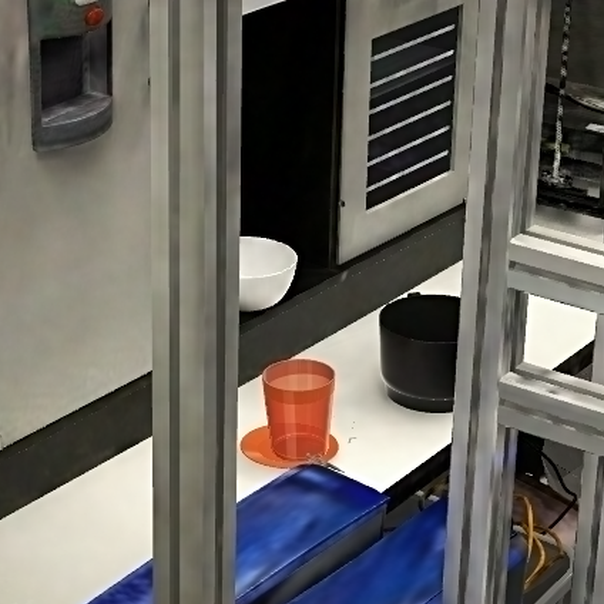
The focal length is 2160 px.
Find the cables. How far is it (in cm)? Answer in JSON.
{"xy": [526, 526], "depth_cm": 250.2}
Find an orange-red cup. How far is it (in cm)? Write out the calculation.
Position in the image: (311, 386)
Endpoints: (298, 358), (298, 461)
Size in pixels = 461 - 358 = 103 px
Physical size ≈ 10.8 cm
Distance from the camera = focal length · physical size / size in pixels = 2160 · 10.8 / 103 = 226.5 cm
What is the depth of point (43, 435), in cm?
208.9
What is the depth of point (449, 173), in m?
2.620
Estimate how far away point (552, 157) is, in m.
2.968
